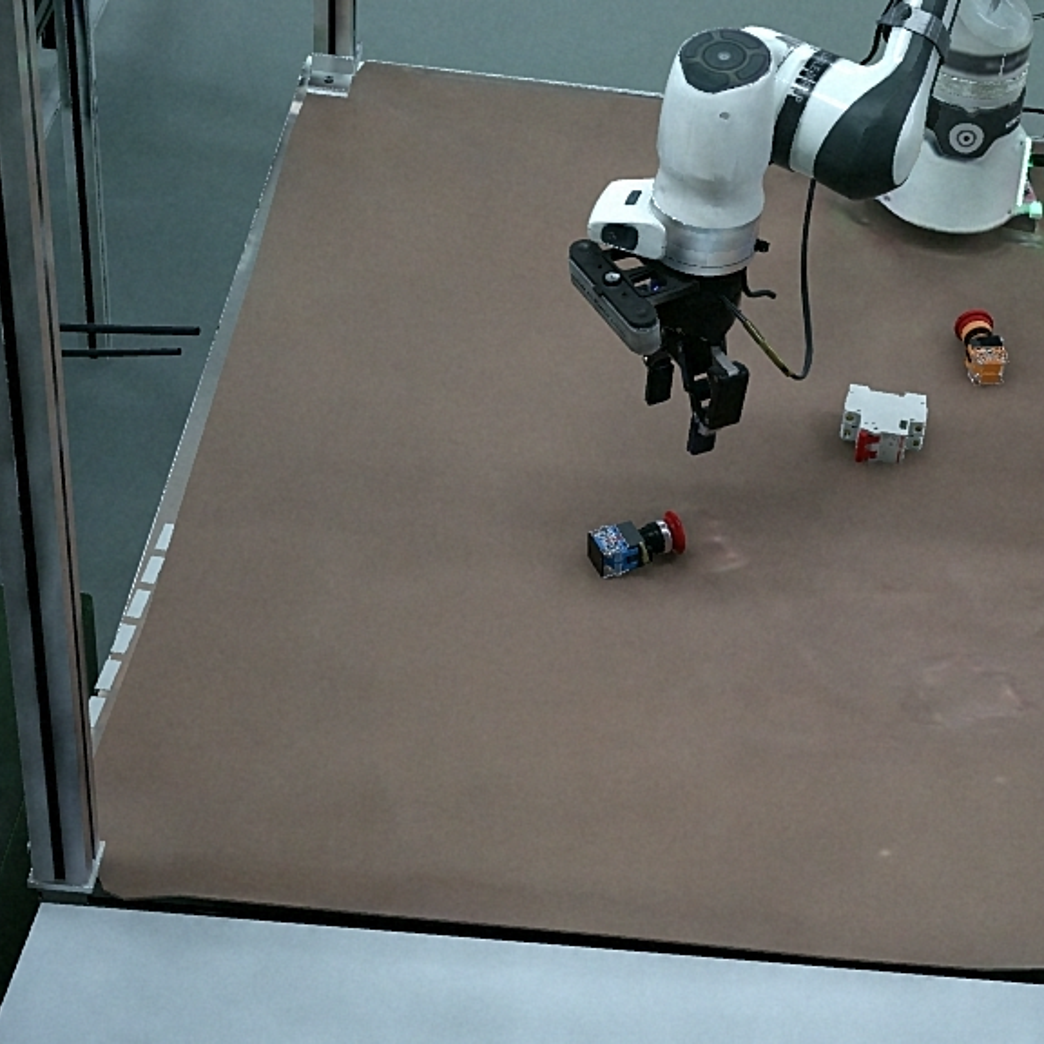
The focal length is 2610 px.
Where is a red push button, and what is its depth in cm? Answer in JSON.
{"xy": [606, 542], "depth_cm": 223.2}
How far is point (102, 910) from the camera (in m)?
1.904
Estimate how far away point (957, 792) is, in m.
2.103
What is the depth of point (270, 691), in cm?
208.6
